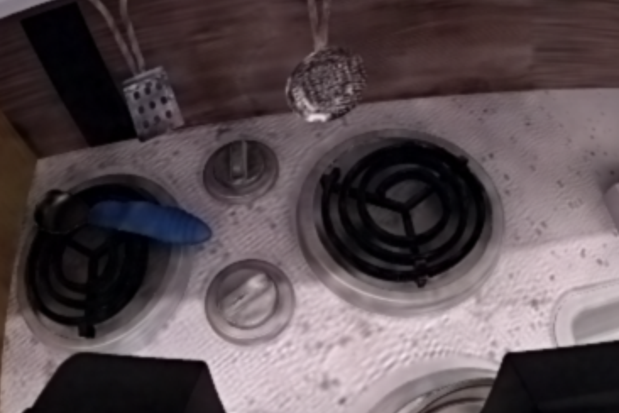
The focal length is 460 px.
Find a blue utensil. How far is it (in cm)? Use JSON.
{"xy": [156, 219], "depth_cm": 25.6}
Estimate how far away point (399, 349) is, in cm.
24.6
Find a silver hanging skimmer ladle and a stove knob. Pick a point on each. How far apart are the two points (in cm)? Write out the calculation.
Silver hanging skimmer ladle: pixel (291, 88), depth ≈ 23.6 cm
Stove knob: pixel (244, 297), depth ≈ 24.1 cm
Gap across the image ≈ 11.5 cm
Depth gap = 24.1 - 23.6 = 0.5 cm
Total distance = √(gap across the image² + depth gap²) = √(11.5² + 0.5²) = 11.5 cm
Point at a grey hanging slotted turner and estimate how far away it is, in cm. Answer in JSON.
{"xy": [169, 124], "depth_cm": 25.6}
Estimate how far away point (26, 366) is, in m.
0.235
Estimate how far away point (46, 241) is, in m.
0.260
